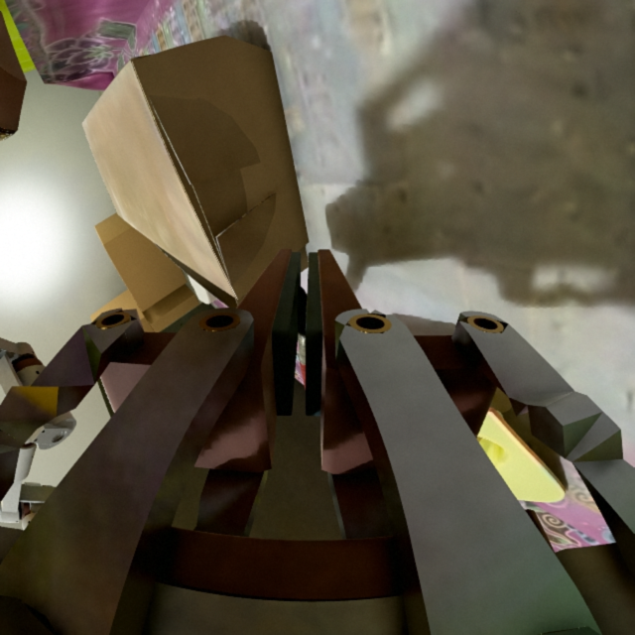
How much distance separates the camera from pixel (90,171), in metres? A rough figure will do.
approximately 1.29 metres
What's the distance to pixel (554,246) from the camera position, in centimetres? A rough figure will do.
approximately 6 centimetres
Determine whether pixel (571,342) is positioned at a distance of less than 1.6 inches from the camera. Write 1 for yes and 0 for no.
0
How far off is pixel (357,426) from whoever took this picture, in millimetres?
approximately 46 millimetres
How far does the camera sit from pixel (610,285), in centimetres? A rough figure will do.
approximately 5 centimetres
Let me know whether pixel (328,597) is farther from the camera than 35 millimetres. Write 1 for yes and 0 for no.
0
